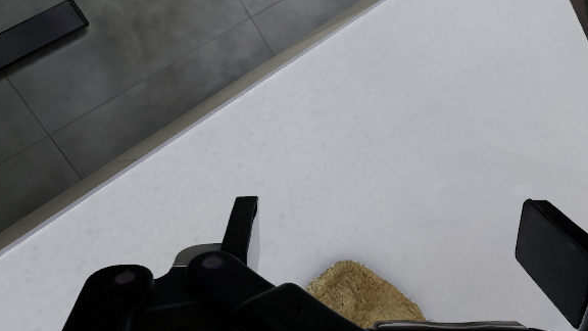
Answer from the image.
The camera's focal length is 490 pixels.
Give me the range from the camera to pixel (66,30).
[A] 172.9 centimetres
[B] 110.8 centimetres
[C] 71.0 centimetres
B
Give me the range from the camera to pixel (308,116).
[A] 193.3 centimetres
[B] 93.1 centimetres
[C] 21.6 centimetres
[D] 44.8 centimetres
D
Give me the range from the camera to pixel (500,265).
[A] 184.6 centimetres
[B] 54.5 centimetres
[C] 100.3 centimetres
B
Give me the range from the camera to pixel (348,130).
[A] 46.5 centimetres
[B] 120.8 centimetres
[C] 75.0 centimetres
A
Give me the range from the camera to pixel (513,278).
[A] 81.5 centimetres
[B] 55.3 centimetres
B
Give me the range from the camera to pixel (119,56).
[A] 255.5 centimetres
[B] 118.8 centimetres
B
